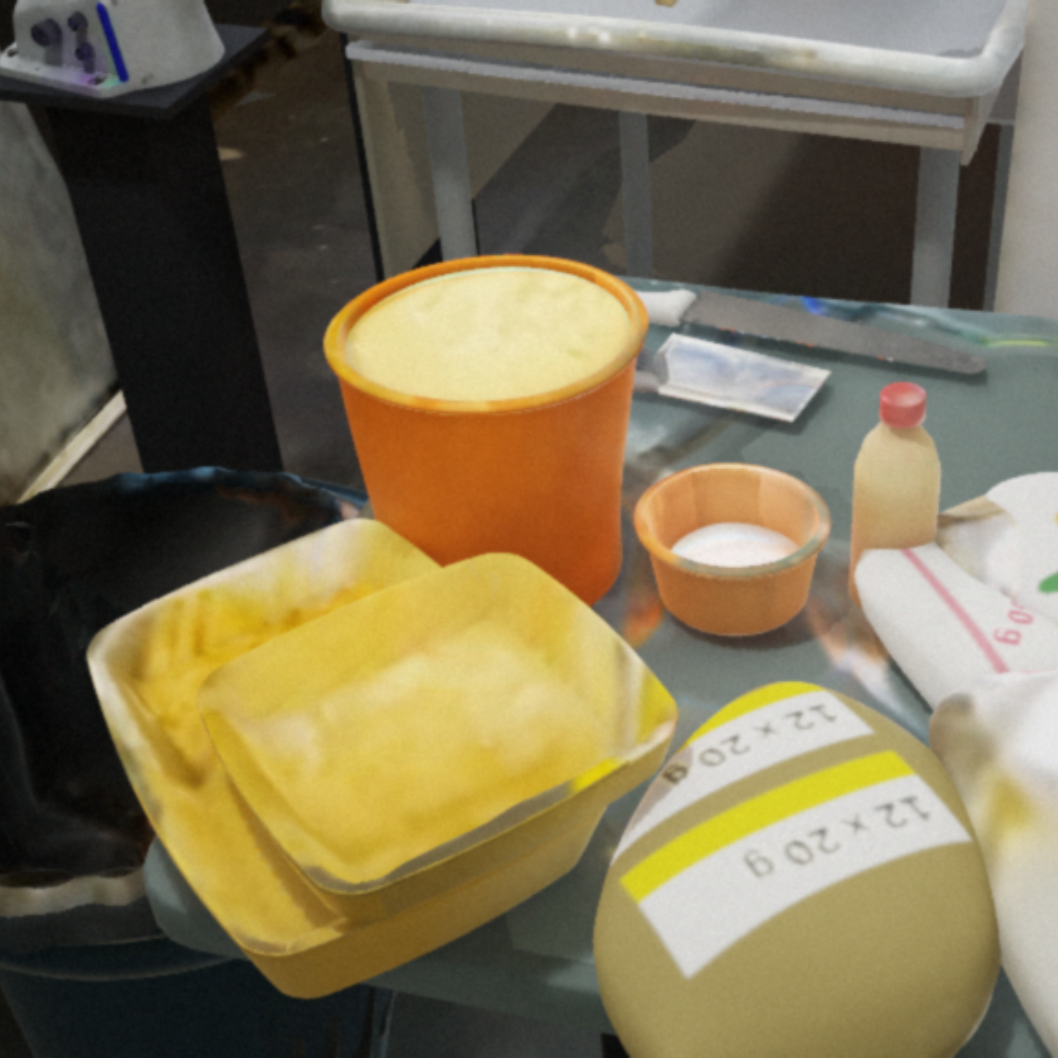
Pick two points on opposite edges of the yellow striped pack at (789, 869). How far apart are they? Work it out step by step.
Physical size ≈ 19.2 cm
Edge pixels: (607, 869), (985, 869)
Apparent size = 985 - 607 = 378 px
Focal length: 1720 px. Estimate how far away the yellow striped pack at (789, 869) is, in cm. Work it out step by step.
Distance = focal length * physical size / apparent size = 1720 * 19.2 / 378 = 87.4 cm
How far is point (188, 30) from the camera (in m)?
1.661
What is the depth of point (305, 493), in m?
1.487
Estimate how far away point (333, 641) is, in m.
0.993
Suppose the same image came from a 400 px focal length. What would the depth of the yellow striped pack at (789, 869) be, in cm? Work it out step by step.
Distance = focal length * physical size / apparent size = 400 * 19.2 / 378 = 20.3 cm
